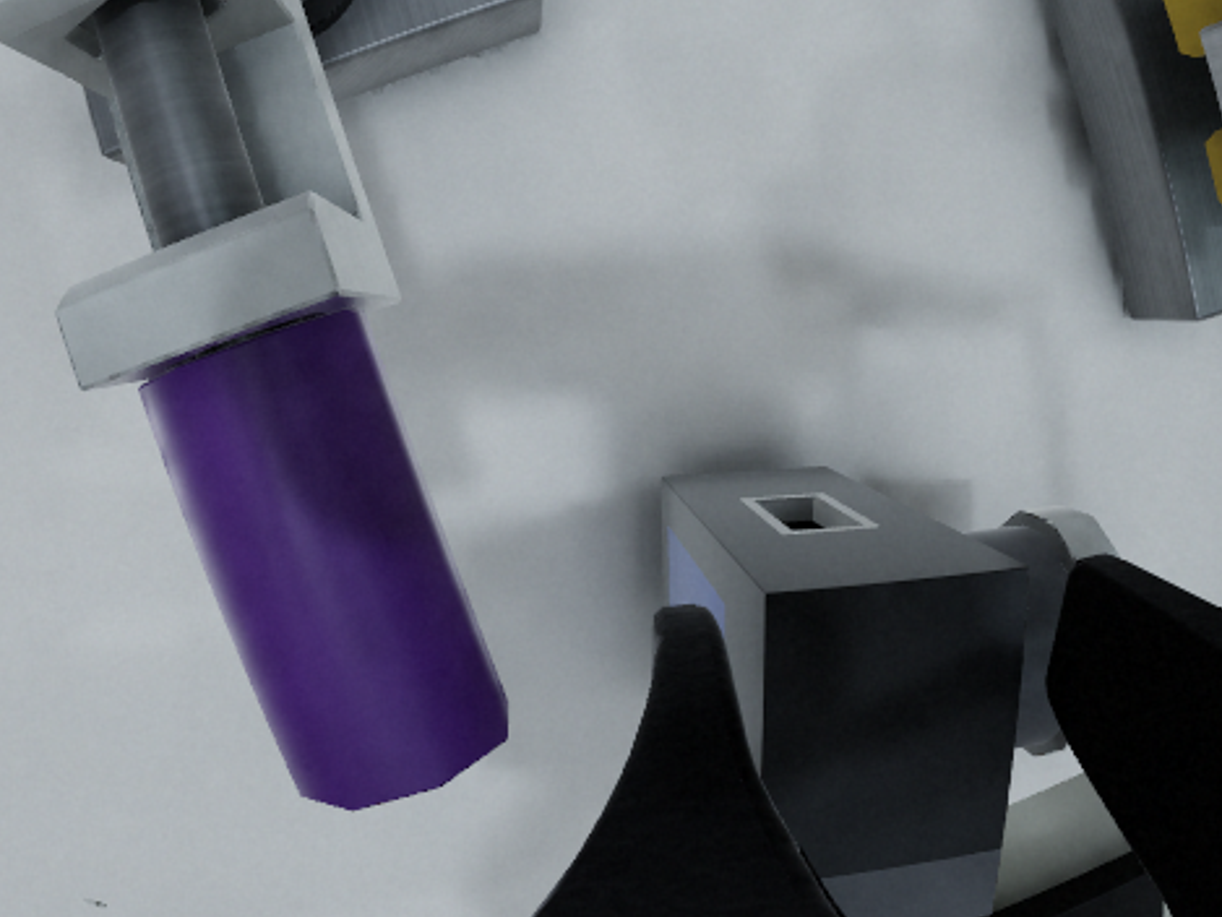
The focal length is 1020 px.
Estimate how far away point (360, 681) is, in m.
0.063
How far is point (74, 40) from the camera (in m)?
0.067
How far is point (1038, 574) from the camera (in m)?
0.141
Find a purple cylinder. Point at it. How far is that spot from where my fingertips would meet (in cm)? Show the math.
Where the fingertips would meet: pixel (893, 646), depth: about 11.6 cm
Purple cylinder: pixel (287, 509), depth: about 6.2 cm
Forward = object depth - fingertip depth = 6.2 - 11.6 = -5.4 cm
Right of the fingertips: about -6.1 cm
Down from the fingertips: about -2.5 cm
Total distance = sqrt(forward^2 + right^2 + down^2) = sqrt((-5.4)^2 + (-6.1)^2 + (-2.5)^2) = 8.5 cm
